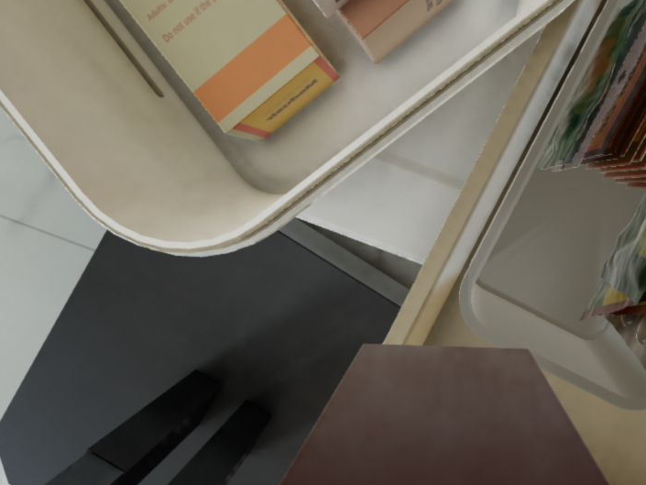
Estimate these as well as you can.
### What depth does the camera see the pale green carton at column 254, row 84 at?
About 271 mm.

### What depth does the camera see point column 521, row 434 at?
About 91 mm.

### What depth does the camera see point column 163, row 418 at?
About 969 mm.

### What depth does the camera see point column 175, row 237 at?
About 212 mm.

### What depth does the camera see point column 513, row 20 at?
About 185 mm.

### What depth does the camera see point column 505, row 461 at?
About 81 mm.

